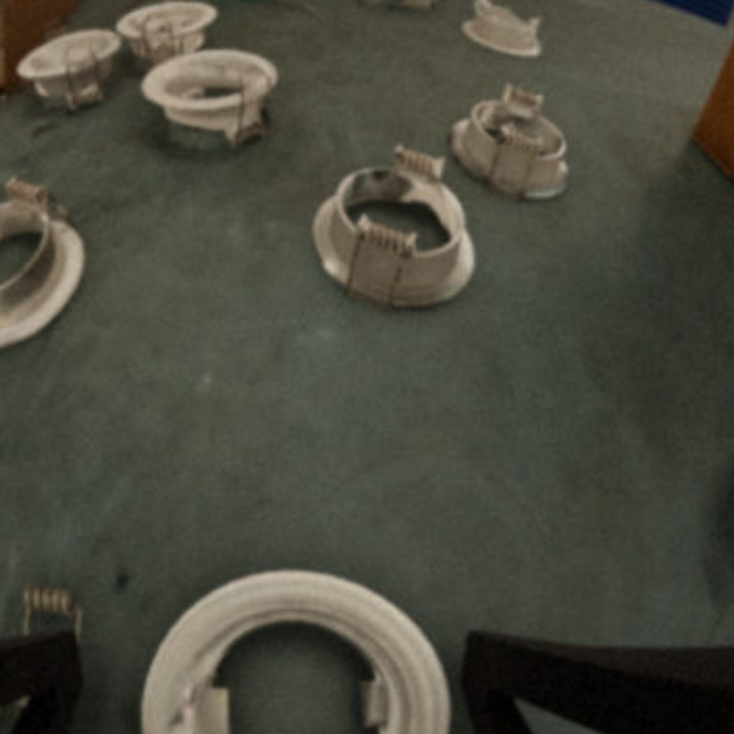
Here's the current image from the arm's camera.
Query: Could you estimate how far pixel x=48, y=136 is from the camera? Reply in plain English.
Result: The distance between the camera and pixel x=48, y=136 comes out to 0.215 m.
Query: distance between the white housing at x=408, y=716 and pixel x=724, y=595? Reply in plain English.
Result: The direct distance between the white housing at x=408, y=716 and pixel x=724, y=595 works out to 0.119 m.
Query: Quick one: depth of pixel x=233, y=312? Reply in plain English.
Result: Pixel x=233, y=312 lies at roughly 0.170 m from the camera.
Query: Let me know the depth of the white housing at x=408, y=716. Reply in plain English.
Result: The white housing at x=408, y=716 appears at a camera distance of 0.093 m.
